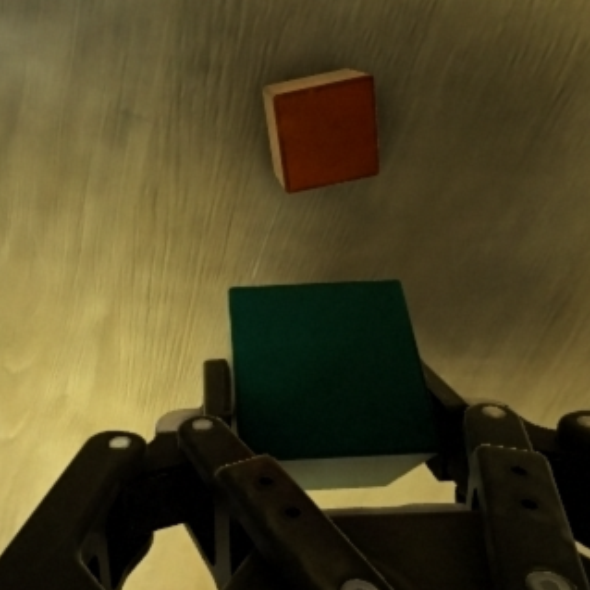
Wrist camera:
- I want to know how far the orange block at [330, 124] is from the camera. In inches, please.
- Estimated at 8.2 in.
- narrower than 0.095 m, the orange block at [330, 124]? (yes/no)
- Yes
